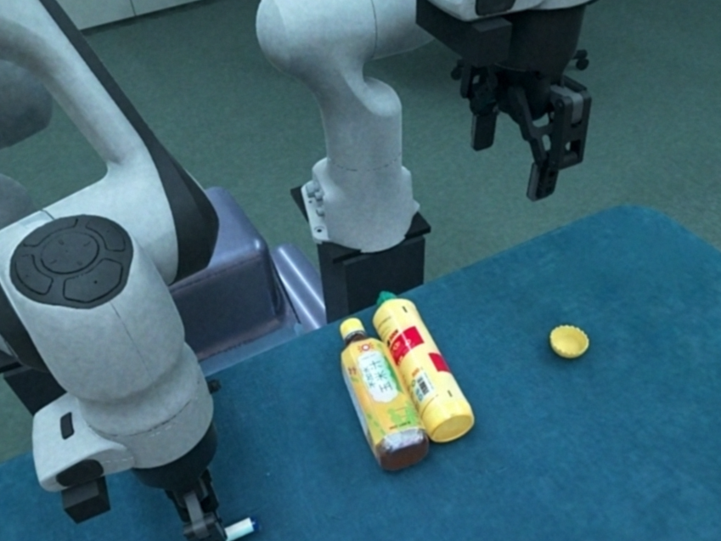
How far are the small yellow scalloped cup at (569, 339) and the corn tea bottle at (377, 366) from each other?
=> About 10.6 in
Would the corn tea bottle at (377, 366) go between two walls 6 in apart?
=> Yes
